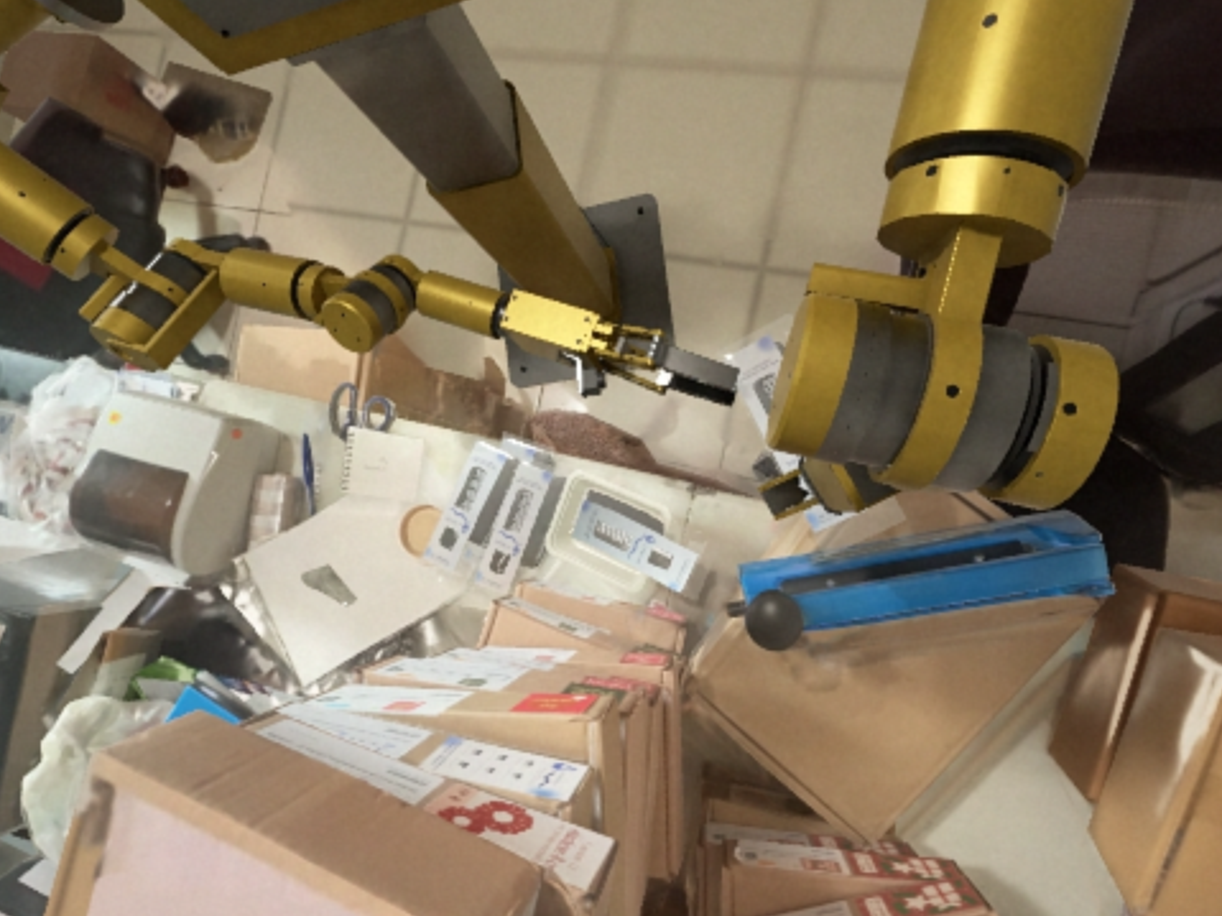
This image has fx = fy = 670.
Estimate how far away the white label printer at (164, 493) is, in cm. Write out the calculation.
Physical size: about 23.8 cm
Endpoints: (143, 571), (189, 403)
Size in pixels = sqrt((189 - 143)^2 + (571 - 403)^2) = 174 px
Depth = focal length * physical size / size in pixels = 670 * 23.8 / 174 = 91.6 cm
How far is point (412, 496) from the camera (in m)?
1.003
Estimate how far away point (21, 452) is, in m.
1.038
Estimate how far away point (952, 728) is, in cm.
68.8
